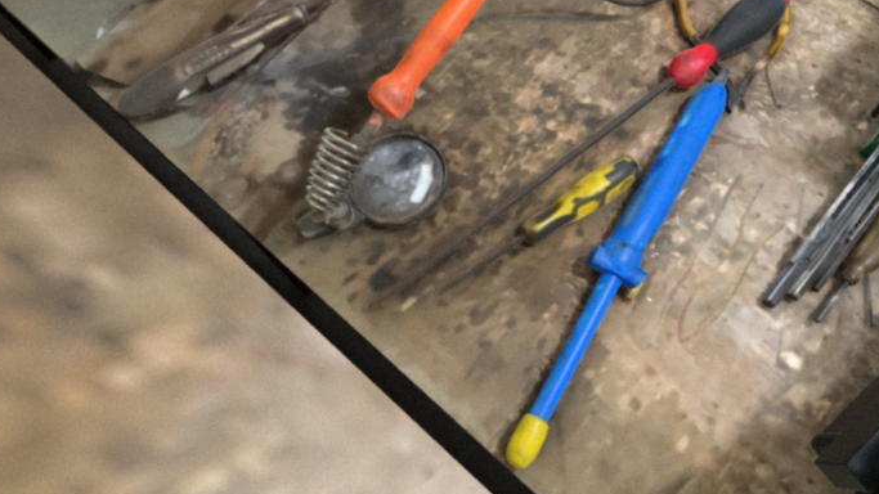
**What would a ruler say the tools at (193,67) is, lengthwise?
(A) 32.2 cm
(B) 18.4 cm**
(B) 18.4 cm

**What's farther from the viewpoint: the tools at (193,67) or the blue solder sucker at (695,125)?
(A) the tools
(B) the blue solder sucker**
(A) the tools

